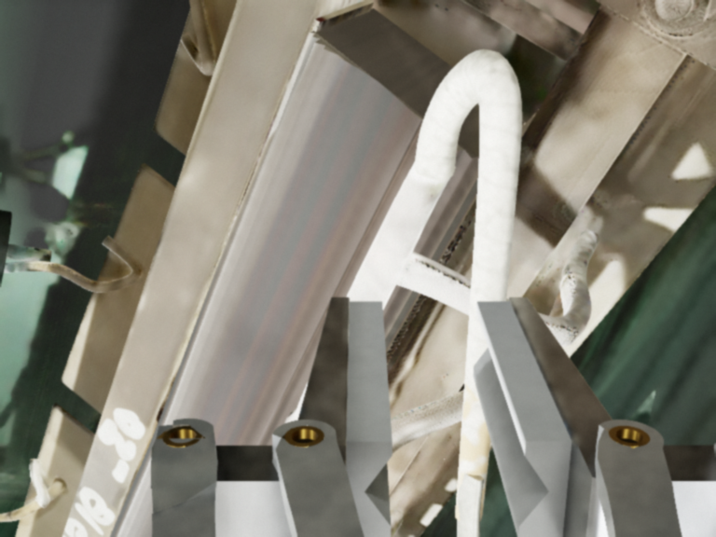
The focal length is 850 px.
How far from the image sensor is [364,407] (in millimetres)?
149

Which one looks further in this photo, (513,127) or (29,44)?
(29,44)

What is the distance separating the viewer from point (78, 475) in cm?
62.5

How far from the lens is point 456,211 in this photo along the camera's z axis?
33.4cm

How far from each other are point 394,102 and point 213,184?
0.122 metres

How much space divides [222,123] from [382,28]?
0.081 m

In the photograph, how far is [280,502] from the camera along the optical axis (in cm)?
12.7

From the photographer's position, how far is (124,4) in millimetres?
535

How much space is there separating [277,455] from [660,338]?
1.003 ft

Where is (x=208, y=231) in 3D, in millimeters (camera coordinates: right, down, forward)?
(-70, -17, 399)

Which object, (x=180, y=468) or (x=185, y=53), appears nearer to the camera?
(x=180, y=468)

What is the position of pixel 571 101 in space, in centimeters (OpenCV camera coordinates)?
(7.7, -6.0, 30.6)

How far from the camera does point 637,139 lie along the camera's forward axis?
14.21 inches

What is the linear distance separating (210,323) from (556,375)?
0.255 metres

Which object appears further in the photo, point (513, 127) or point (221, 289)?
point (221, 289)

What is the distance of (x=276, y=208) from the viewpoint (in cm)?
33.6

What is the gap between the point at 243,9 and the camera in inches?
13.52
